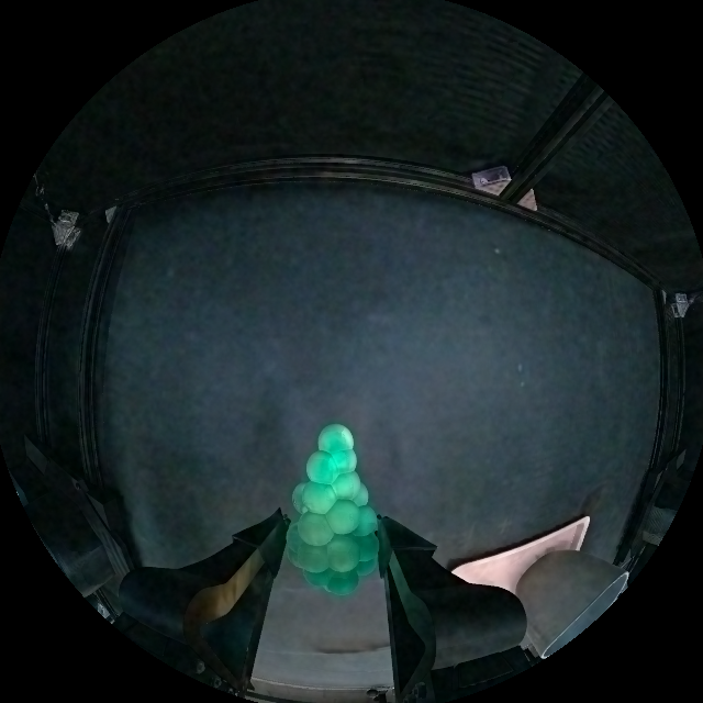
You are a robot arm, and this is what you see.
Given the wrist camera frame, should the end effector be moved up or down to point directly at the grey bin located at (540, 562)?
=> Down.
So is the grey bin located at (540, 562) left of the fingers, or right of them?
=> Right.
